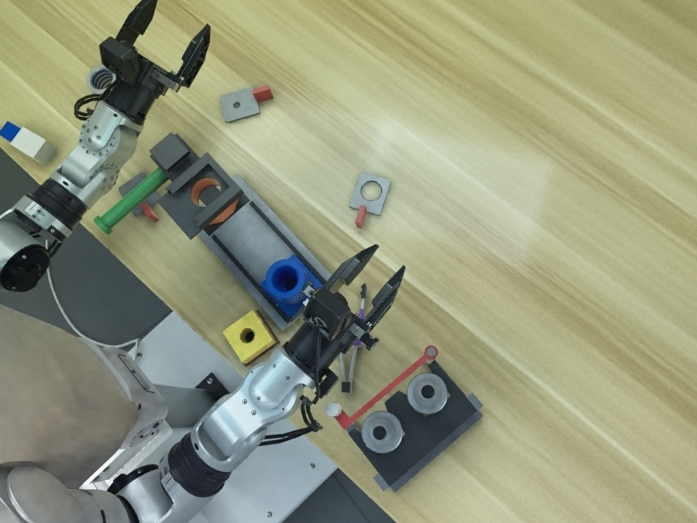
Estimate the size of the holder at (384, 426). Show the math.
Real span ~ 4.4 cm
Edges: (381, 410), (381, 453)
Span in pixels = 453 - 410 = 43 px
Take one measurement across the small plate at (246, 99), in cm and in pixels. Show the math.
Real span ~ 7.7 cm
Edges: (221, 110), (272, 95)
Span in pixels = sqrt((272 - 221)**2 + (110 - 95)**2) = 53 px
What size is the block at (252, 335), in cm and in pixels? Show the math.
Real span ~ 5.6 cm
Edges: (233, 349), (268, 324)
Span in pixels = sqrt((268 - 233)**2 + (349 - 324)**2) = 43 px
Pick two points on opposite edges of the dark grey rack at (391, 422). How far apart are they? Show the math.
Real span ~ 12.5 cm
Edges: (360, 449), (449, 375)
Span in pixels = sqrt((449 - 360)**2 + (449 - 375)**2) = 116 px
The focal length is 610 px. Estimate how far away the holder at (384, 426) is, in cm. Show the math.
Depth = focal length * real span / span in pixels = 610 * 4.4 / 43 = 62.4 cm
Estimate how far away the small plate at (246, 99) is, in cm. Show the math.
Depth = focal length * real span / span in pixels = 610 * 7.7 / 53 = 88.6 cm
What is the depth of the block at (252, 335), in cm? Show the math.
Depth = focal length * real span / span in pixels = 610 * 5.6 / 43 = 79.4 cm
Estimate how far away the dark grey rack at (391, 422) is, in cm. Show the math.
Depth = focal length * real span / span in pixels = 610 * 12.5 / 116 = 65.7 cm
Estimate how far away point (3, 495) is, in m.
0.442
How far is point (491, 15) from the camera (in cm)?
88.1
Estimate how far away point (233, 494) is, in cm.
127.9
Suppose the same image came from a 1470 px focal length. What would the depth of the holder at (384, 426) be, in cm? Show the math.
Depth = focal length * real span / span in pixels = 1470 * 4.4 / 43 = 150.4 cm
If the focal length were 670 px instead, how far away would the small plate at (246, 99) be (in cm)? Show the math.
Depth = focal length * real span / span in pixels = 670 * 7.7 / 53 = 97.3 cm
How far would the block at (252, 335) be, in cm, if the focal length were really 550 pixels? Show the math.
Depth = focal length * real span / span in pixels = 550 * 5.6 / 43 = 71.6 cm
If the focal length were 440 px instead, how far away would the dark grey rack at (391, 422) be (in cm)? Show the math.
Depth = focal length * real span / span in pixels = 440 * 12.5 / 116 = 47.4 cm
